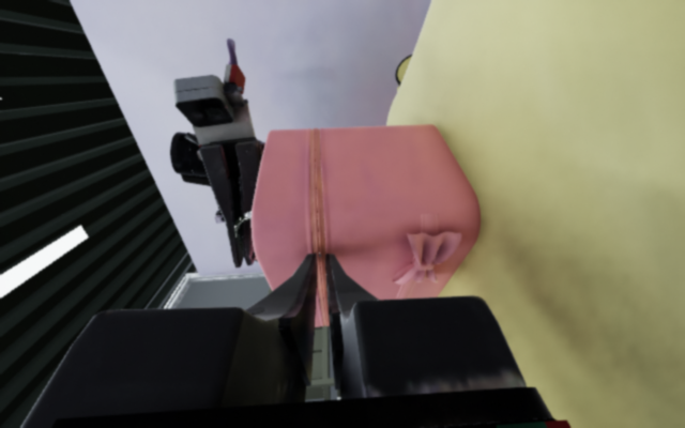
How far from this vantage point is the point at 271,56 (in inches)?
27.52

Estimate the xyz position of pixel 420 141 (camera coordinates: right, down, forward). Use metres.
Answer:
(0.058, -0.054, 0.187)

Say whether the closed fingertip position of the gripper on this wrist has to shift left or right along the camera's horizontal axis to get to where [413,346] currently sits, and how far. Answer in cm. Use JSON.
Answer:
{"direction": "right", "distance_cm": 2.2}

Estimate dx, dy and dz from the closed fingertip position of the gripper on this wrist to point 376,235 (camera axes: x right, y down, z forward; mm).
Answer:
(33, -7, 5)

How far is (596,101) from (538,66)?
0.098ft

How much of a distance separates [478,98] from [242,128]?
0.226 m

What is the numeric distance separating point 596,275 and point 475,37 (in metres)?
0.139

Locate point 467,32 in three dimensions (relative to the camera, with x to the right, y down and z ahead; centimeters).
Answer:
(7.8, -11.3, 15.6)

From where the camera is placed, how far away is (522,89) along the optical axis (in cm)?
11.4

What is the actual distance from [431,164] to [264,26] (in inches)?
28.64

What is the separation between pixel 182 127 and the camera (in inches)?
30.87

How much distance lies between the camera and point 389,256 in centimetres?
16.3

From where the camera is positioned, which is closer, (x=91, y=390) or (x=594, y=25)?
(x=91, y=390)

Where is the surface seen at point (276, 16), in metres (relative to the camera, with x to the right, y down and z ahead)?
(-0.172, -0.516, 0.654)

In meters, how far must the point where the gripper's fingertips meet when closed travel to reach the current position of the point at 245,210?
0.134

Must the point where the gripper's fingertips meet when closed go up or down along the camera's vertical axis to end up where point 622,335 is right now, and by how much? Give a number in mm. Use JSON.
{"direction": "down", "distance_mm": 19}

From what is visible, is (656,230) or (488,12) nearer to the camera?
(656,230)

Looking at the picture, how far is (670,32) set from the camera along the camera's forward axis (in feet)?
0.238

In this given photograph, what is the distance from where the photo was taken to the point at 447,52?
18.3cm

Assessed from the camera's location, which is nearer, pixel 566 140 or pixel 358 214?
pixel 566 140

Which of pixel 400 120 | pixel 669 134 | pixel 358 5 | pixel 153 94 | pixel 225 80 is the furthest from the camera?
pixel 153 94

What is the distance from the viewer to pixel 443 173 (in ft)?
0.538

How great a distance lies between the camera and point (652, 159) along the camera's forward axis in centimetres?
7.5

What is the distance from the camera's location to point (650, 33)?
0.075m

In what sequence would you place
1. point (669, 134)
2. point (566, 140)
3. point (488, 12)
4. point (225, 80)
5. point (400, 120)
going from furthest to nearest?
point (400, 120)
point (225, 80)
point (488, 12)
point (566, 140)
point (669, 134)

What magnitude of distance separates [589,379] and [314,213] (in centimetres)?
13.5

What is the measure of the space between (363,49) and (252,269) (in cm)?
94.5
